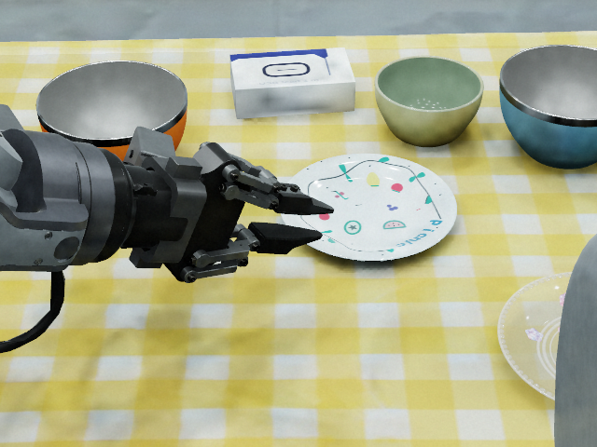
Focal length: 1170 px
Q1. how about pixel (343, 256), is it farther than 150 cm from the camera
A1. No.

Q2. depth from camera for the small white box located at (305, 80)
A2. It's about 105 cm away.

Q3. For this image, determine the depth of the green ceramic bowl located at (441, 98).
A3. It's about 105 cm away.

Q4. Next, the distance between pixel (474, 101) and the green ceramic bowl located at (441, 98).
A4. Roughly 7 cm.

